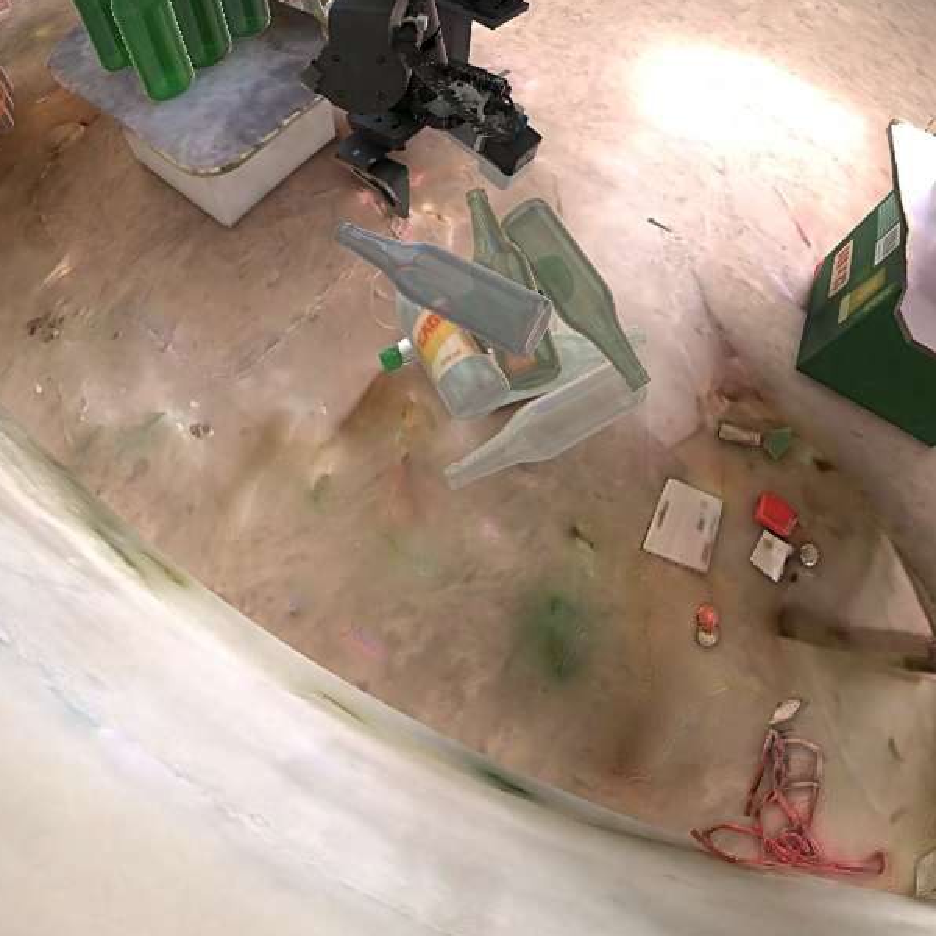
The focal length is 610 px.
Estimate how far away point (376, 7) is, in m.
0.28
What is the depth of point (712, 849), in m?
0.56
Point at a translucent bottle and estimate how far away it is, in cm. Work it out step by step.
Position in the image: (437, 270)
Opposite edges: (426, 309), (454, 252)
Apparent span = sqrt((454 - 426)^2 + (309 - 252)^2) = 64 px
True span ≈ 6.8 cm
Depth = focal length * true span / apparent span = 610 * 6.8 / 64 = 64.8 cm
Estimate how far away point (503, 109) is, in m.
0.35
